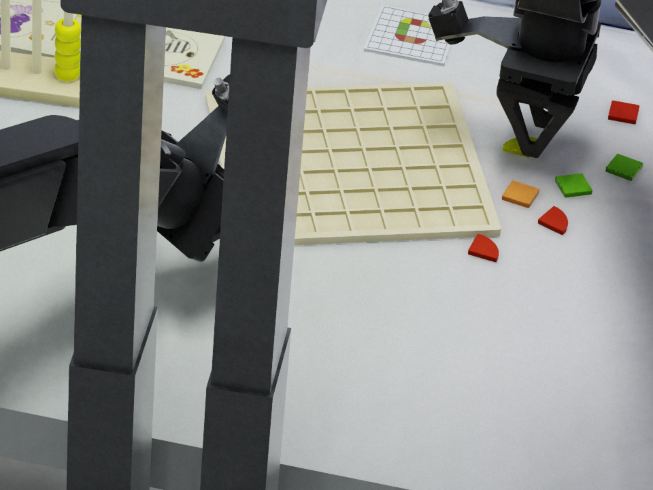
<question>depth from camera for the white pattern card seen at 400,26</question>
<answer>2.57m</answer>
<question>I'm trying to tell which is farther from the camera, the spot at 545,56 or the spot at 108,436.</question>
<answer>the spot at 545,56</answer>
<question>Now determine: the spot at 269,141 or the spot at 327,135, which is farther from the camera?</question>
<answer>the spot at 327,135</answer>
<question>Give me the direct distance from the white pattern card seen at 400,26 to the spot at 26,26.</question>
<answer>0.34m</answer>
<question>Depth of the spot at 26,26 from the viewer?</question>
<answer>2.52m</answer>
<question>So how far away from us is the spot at 572,15 in this picture?</question>
<answer>2.29m</answer>
<question>Give the 3D distance separating the spot at 269,141 and the spot at 572,15.</question>
<answer>0.61m</answer>
